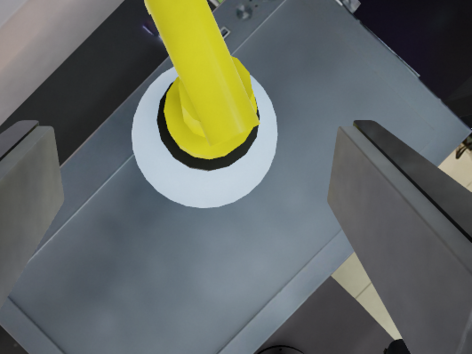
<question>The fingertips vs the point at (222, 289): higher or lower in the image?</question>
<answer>higher</answer>
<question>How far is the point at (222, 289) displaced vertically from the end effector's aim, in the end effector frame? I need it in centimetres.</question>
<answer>down by 18.0</answer>
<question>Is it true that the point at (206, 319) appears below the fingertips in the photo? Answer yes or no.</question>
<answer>yes</answer>
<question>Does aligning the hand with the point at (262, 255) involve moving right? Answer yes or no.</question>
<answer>yes</answer>
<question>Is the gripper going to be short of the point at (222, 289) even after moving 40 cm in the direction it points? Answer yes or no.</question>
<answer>no</answer>
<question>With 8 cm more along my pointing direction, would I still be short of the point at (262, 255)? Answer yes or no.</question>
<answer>yes</answer>
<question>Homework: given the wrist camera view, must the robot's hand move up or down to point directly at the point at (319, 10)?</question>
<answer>up</answer>
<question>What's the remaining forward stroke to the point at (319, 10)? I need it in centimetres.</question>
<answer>26.6</answer>
